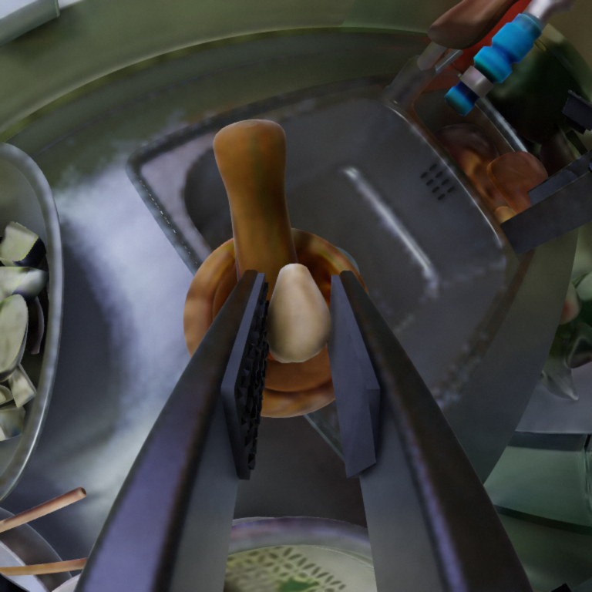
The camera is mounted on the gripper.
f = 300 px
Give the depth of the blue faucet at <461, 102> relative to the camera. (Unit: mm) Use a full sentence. Measured from the camera, the blue faucet at <461, 102> is 189mm away.
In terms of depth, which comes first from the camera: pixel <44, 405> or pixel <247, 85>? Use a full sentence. Comparing pixel <44, 405> and pixel <247, 85>, the smaller distance from the camera belongs to pixel <44, 405>.
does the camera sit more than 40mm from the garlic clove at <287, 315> yes
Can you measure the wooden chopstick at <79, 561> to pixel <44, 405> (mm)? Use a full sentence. The segment joining the wooden chopstick at <79, 561> and pixel <44, 405> has a length of 93mm.
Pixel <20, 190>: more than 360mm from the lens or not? no
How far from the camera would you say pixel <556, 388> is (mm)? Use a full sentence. Seen from the camera, pixel <556, 388> lies at a depth of 643mm.
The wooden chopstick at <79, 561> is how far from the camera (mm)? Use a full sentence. The wooden chopstick at <79, 561> lies at roughly 88mm from the camera.
